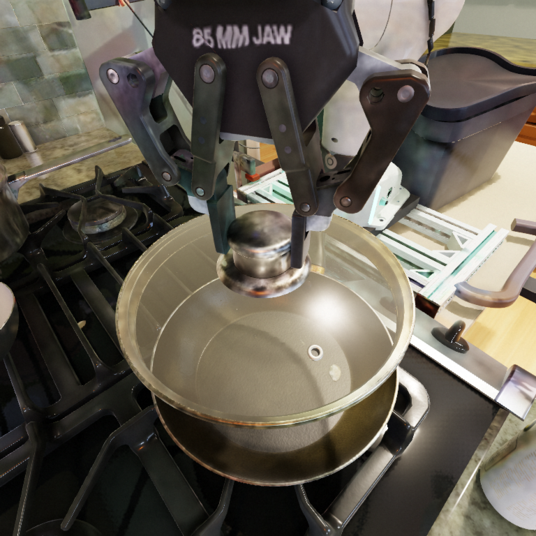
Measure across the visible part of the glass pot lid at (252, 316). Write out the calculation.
Actual size ~ 18.1 cm
Edges: (115, 316), (415, 316)
Size in the image = 415 - 115 = 300 px
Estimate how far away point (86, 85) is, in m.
0.87
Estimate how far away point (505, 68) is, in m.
0.77
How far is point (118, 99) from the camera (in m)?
0.15
